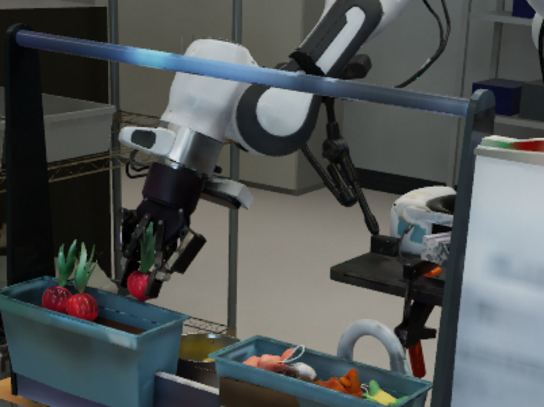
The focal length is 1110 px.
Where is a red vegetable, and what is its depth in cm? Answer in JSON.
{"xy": [144, 275], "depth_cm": 149.9}
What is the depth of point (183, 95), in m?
1.458
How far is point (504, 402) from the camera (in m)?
1.257
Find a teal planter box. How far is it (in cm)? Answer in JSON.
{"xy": [114, 353], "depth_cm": 143.4}
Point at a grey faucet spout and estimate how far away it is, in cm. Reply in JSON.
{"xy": [379, 333], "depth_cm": 135.3}
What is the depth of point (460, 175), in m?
1.179
